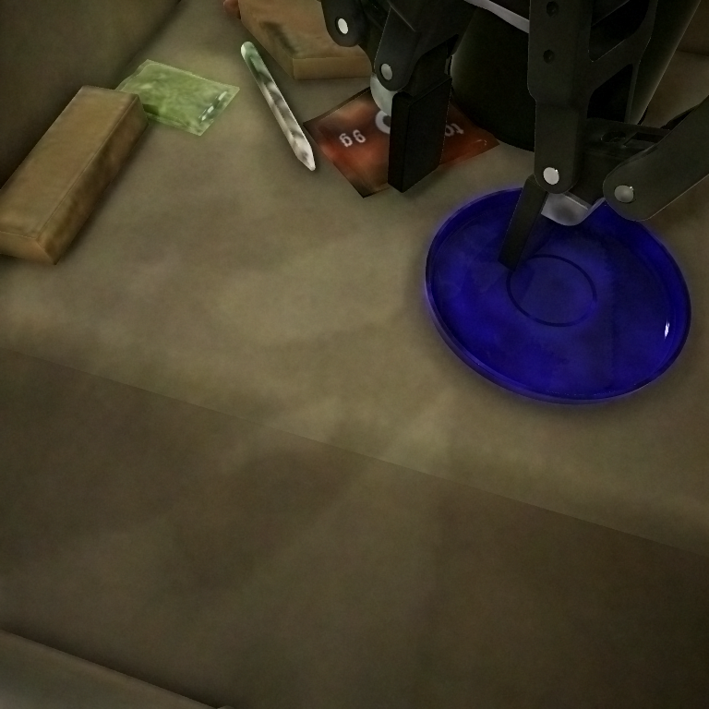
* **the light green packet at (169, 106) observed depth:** 0.228 metres.
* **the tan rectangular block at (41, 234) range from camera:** 0.182 metres.
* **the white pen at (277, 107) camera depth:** 0.224 metres.
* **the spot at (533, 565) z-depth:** 0.144 metres.
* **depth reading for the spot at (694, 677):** 0.131 metres.
